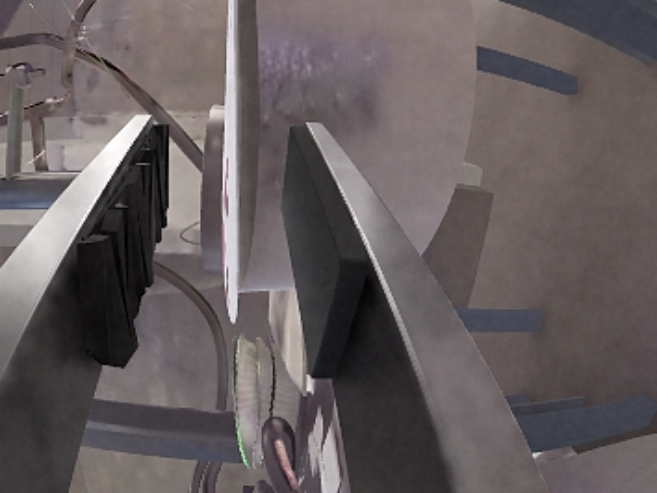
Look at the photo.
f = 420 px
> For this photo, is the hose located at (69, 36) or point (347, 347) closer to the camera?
point (347, 347)
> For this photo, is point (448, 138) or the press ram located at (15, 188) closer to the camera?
point (448, 138)
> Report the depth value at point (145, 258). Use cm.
5.9 cm
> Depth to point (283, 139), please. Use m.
0.122 m
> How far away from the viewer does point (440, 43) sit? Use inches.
4.9 in
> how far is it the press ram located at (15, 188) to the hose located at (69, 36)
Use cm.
26.5 cm
